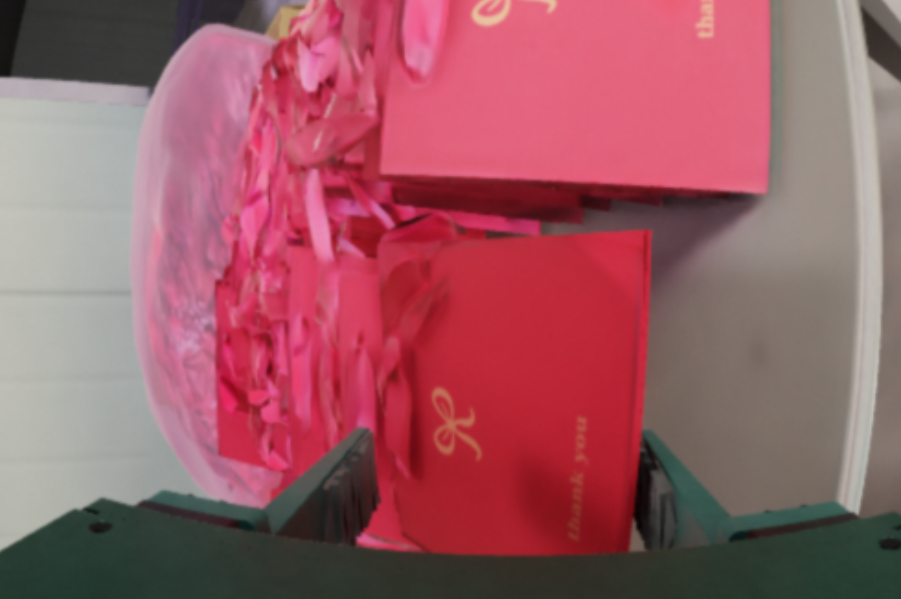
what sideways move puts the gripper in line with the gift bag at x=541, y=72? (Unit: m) It comes to 0.013 metres right.
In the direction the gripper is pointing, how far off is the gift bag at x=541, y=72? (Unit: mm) 20 millimetres more.
